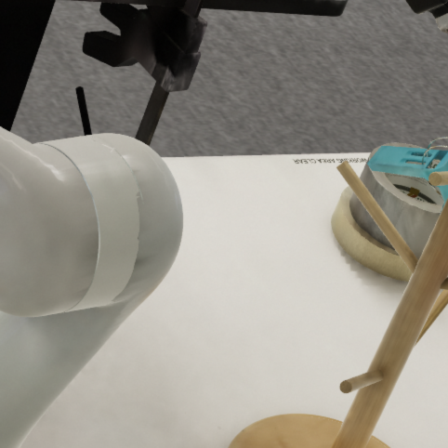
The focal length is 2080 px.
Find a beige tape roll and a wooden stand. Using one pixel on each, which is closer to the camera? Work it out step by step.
Beige tape roll: pixel (366, 253), depth ≈ 180.4 cm
Wooden stand: pixel (434, 270), depth ≈ 141.9 cm
Comparison: 141.9 < 180.4
Closer to the camera: wooden stand
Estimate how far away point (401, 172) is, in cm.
145.4
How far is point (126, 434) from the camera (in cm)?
151.3
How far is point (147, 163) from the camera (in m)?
1.094
